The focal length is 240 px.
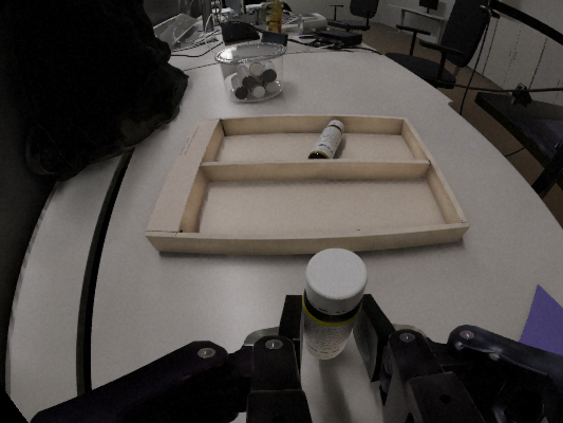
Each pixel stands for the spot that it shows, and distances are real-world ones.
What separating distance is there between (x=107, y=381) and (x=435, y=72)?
1.811 metres

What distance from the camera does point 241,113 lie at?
1.163ft

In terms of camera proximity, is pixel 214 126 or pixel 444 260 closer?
pixel 444 260

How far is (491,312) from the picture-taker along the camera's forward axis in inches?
5.64

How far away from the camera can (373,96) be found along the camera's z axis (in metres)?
0.377

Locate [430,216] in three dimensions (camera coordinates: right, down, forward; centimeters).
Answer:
(14.7, 0.6, 21.1)

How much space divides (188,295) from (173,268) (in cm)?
3.1

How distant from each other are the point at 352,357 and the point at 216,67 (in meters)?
0.639

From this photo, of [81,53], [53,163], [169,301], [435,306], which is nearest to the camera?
[435,306]

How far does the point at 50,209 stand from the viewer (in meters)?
0.257

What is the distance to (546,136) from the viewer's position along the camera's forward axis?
0.238m

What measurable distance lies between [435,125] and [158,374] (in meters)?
0.425

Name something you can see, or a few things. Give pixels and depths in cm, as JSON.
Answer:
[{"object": "clear round tub", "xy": [241, 78], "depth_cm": 34.1}, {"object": "wooden tray", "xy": [376, 197], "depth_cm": 23.2}]

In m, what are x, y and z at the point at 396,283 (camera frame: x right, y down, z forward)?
(0.092, 0.060, 0.176)

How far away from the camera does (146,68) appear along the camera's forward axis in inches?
11.79

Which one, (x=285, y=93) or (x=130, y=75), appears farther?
(x=285, y=93)

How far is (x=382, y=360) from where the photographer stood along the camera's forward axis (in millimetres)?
67

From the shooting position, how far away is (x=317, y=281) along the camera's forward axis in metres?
0.075
